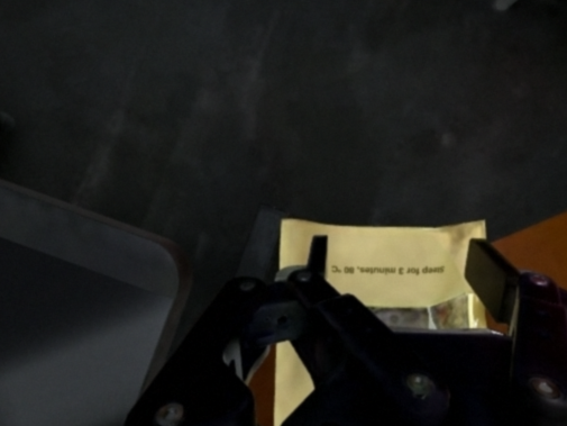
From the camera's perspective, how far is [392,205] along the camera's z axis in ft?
2.875

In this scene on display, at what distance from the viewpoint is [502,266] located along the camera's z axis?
11.8 centimetres

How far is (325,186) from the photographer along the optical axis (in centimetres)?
91.0

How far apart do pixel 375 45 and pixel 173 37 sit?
572 mm

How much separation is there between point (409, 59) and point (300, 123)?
1.161 ft

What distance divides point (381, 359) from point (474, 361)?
1.03 inches

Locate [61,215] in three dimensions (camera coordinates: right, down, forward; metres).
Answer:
(-0.110, 0.001, 0.190)

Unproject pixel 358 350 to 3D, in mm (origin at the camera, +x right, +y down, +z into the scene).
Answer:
(18, 31, 75)

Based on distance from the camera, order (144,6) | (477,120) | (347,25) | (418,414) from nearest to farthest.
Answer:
(418,414), (477,120), (347,25), (144,6)

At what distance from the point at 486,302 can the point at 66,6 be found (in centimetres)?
131.6

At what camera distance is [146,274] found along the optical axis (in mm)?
181

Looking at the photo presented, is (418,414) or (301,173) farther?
(301,173)

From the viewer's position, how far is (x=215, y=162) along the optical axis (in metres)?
0.965

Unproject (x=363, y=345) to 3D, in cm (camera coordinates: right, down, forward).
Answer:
(1.9, 3.1, 7.6)

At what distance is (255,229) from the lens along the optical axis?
855 millimetres

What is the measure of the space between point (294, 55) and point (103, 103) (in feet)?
1.816

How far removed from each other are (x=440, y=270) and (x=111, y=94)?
1060mm

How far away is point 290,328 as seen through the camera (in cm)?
11.5

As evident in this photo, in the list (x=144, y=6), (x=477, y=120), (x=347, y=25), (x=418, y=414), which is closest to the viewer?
(x=418, y=414)

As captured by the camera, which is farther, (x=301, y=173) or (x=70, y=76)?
(x=70, y=76)

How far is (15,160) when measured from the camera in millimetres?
1062

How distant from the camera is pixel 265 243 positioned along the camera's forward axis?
85.0cm

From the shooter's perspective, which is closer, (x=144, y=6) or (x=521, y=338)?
(x=521, y=338)
